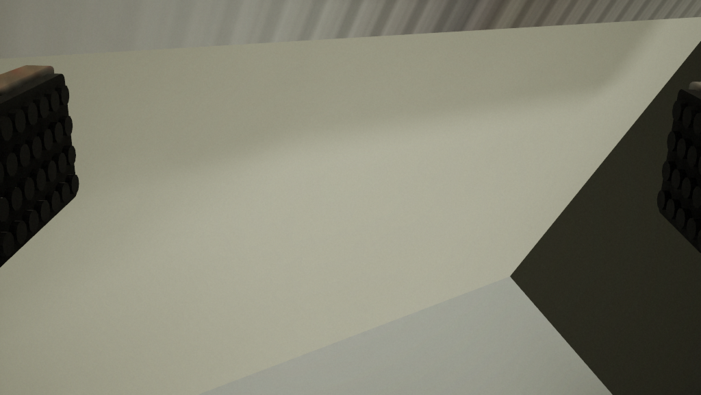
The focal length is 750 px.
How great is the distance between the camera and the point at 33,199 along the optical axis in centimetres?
10.6

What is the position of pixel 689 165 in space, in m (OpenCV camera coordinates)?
(0.049, -0.005, 0.108)

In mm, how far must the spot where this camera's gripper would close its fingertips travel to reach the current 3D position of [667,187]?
51

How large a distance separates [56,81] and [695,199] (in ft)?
0.312

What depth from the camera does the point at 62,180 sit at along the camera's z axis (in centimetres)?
11.6

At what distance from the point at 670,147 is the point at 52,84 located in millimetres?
94

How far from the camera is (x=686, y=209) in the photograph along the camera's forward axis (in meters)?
0.110

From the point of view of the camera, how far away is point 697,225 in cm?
10.5

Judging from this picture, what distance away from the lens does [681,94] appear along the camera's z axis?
11.4cm

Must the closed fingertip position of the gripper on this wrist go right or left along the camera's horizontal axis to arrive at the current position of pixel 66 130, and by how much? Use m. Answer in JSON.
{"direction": "left", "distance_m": 0.047}

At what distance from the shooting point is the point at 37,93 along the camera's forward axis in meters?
0.107

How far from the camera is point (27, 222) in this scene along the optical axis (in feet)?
0.337

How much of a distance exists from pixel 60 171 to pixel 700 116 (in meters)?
0.093

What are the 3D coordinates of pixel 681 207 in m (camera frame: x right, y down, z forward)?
(0.050, 0.001, 0.113)

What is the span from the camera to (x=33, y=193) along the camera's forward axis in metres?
0.104

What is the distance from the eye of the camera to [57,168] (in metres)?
0.112

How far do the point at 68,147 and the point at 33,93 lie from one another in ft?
0.043

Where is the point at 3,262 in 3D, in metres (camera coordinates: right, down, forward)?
(-0.045, 0.009, 0.098)

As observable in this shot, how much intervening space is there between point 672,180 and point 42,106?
93 mm

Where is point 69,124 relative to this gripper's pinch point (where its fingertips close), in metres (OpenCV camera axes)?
(-0.047, 0.003, -0.018)
